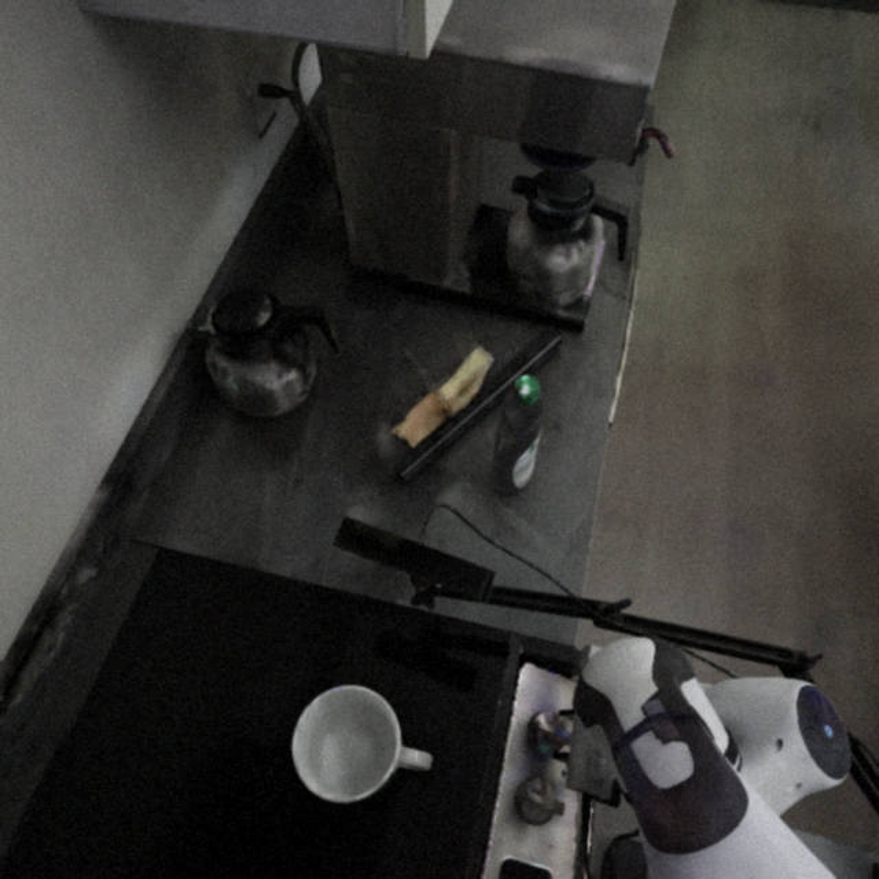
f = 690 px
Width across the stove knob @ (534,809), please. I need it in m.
0.050 metres.
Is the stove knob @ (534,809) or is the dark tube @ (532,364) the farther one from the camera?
The dark tube.
